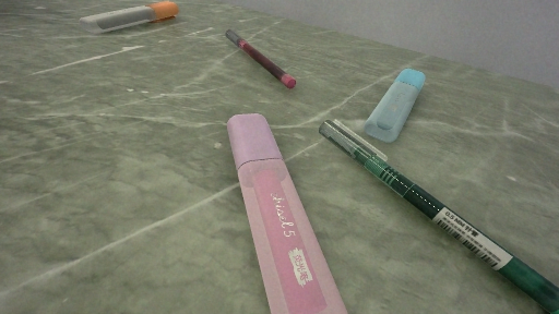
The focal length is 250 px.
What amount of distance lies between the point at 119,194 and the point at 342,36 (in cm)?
38.6

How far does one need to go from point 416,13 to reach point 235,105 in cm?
34.3

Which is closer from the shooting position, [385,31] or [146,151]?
[146,151]

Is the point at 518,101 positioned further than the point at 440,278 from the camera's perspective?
Yes

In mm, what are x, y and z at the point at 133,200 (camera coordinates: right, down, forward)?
(-67, 20, 113)

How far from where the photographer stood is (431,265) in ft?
0.350

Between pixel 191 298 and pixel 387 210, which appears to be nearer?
pixel 191 298

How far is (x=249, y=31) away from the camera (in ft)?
1.136

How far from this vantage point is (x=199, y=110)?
0.176 metres

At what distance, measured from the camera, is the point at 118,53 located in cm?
23.2

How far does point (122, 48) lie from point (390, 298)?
296 mm

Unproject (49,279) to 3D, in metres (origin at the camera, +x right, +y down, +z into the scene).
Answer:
(-0.079, 0.042, 0.084)

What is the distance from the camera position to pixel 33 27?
25.5cm

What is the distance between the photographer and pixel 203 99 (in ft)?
0.617

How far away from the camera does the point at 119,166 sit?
12.7 centimetres

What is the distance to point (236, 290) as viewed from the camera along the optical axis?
89mm
